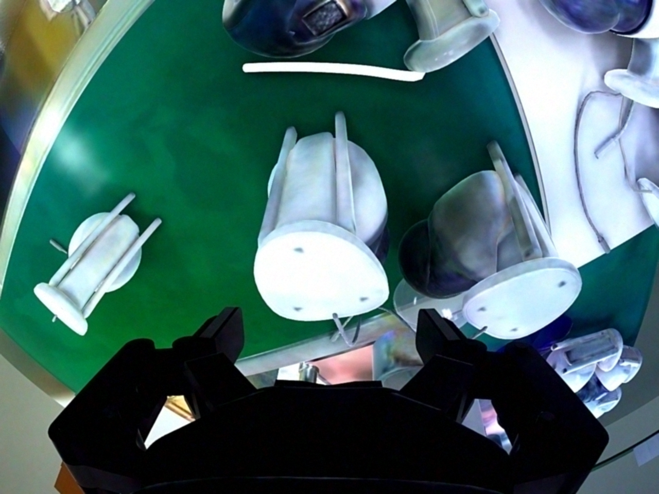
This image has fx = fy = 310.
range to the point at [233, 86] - 23.3 cm
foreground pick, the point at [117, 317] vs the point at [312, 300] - the point at [312, 300]
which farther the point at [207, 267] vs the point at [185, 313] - the point at [185, 313]
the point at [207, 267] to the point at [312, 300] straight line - 23.0 cm
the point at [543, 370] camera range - 7.6 cm
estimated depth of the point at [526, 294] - 15.8 cm
